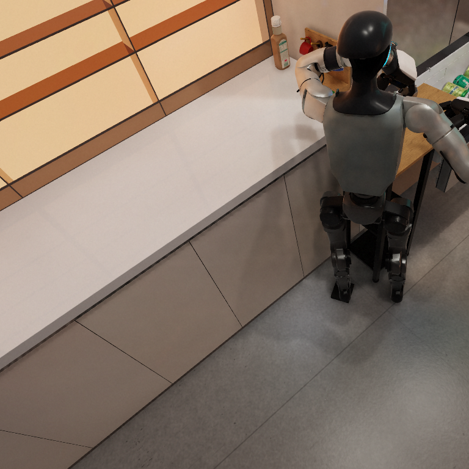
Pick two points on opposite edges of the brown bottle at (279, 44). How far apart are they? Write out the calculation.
True size ≈ 17.6 cm
Edges: (276, 25), (283, 69)
Apparent size = √((283 - 276)² + (69 - 25)²) = 45 px
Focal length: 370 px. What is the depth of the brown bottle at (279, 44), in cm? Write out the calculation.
Distance = focal length × true size / apparent size = 370 × 17.6 / 45 = 144.7 cm
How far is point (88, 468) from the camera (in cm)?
155.9
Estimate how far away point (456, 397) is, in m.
1.506
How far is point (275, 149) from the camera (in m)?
1.285
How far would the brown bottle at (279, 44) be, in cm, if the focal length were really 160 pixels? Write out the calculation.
Distance = focal length × true size / apparent size = 160 × 17.6 / 45 = 62.6 cm
